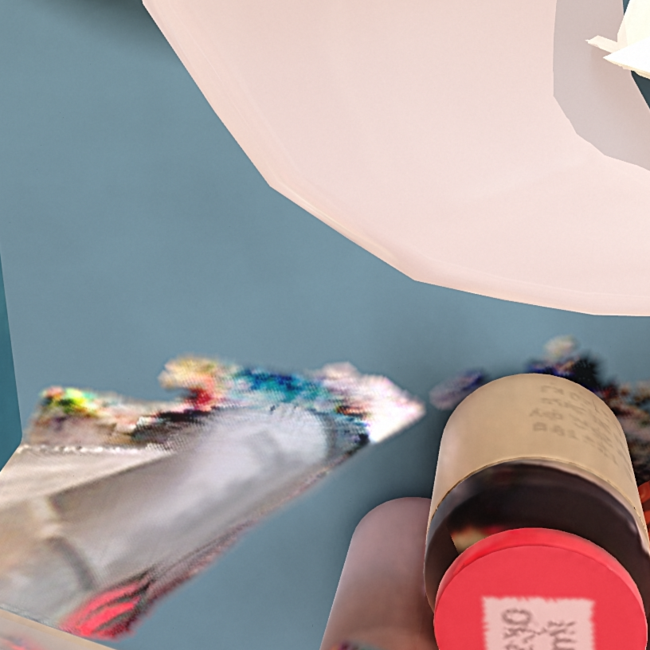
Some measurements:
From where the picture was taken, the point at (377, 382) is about 30.3 centimetres away.
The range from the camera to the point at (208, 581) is 34.5 centimetres.
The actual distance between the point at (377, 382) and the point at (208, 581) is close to 10.7 centimetres.
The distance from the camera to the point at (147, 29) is 27.7 centimetres.
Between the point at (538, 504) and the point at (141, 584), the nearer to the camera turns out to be the point at (538, 504).
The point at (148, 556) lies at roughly 34.6 centimetres from the camera.
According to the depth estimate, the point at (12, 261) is 31.3 centimetres from the camera.
